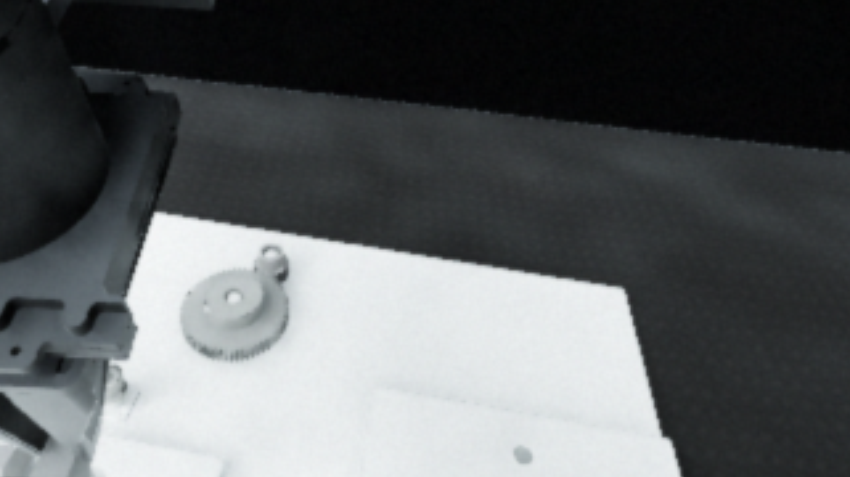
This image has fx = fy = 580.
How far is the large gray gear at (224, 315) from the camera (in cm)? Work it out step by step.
True size ≈ 6.1 cm
Edges: (180, 315), (287, 315)
Apparent size = 287 - 180 = 107 px
Depth = focal length * true size / apparent size = 580 * 6.1 / 107 = 33.1 cm
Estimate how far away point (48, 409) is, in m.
0.157
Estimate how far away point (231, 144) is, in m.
0.491
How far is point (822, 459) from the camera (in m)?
0.306
